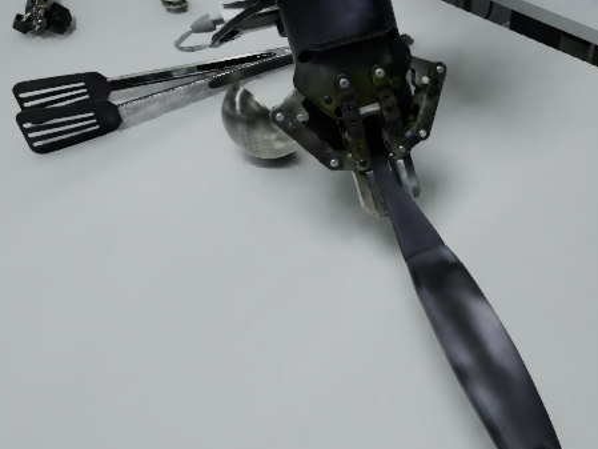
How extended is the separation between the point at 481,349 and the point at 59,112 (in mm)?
489

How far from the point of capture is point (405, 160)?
34.5cm

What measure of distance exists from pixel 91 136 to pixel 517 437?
522 mm

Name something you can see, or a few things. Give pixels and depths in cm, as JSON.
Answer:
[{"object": "utensil", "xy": [241, 123], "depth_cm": 47.3}, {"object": "black ladle", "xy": [465, 347], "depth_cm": 25.4}]

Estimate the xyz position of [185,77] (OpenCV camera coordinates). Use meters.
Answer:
(-0.134, -0.185, 0.646)

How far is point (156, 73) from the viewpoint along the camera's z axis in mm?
640

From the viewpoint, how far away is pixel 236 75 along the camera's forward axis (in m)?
0.62

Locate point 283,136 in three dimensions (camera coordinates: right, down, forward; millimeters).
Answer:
(-11, -83, 477)

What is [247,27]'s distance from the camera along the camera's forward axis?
0.39 meters

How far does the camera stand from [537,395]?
23.6cm

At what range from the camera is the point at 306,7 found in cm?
28.8

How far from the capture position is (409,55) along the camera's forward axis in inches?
12.57

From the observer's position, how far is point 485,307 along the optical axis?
26.4 centimetres
